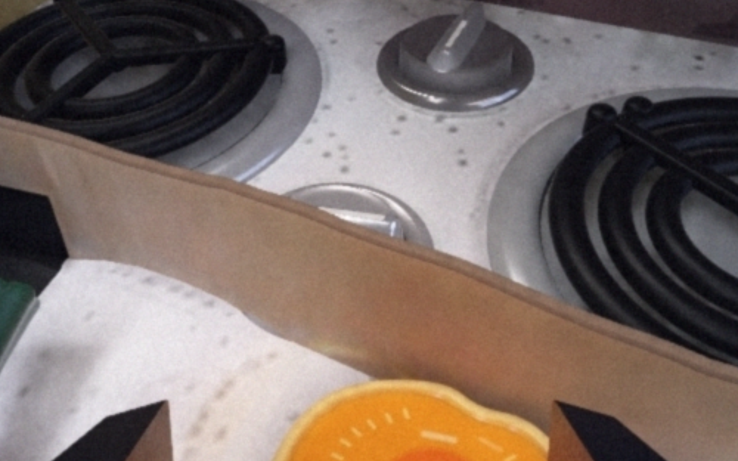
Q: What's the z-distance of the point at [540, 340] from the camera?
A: Around 4.6 in.
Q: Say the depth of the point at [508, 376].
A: Around 5.1 in.
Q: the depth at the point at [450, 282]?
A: Around 4.8 in.
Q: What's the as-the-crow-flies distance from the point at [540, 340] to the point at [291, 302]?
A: Around 2.2 in.
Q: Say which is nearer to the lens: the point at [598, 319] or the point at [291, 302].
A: The point at [598, 319].
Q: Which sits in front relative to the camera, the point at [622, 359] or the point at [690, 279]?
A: The point at [622, 359].
